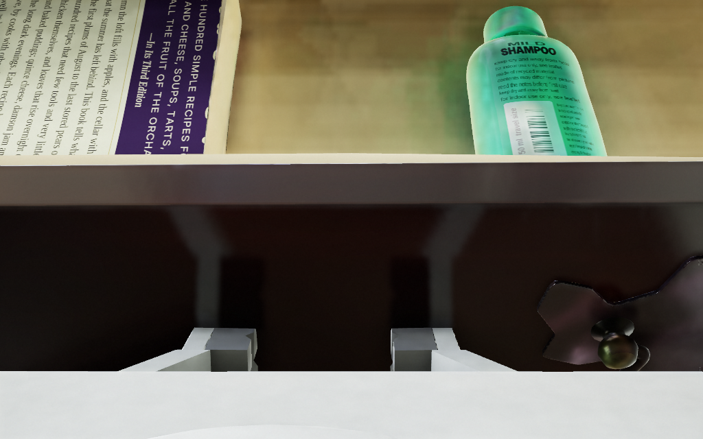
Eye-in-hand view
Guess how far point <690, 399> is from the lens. Maybe 5.2 inches.
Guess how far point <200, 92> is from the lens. Maybe 9.9 inches.
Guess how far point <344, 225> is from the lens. Maybe 6.6 inches.
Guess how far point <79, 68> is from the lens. Maybe 10.2 inches.
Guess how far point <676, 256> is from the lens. Maybe 6.9 inches.
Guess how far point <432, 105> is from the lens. Maybe 11.6 inches.
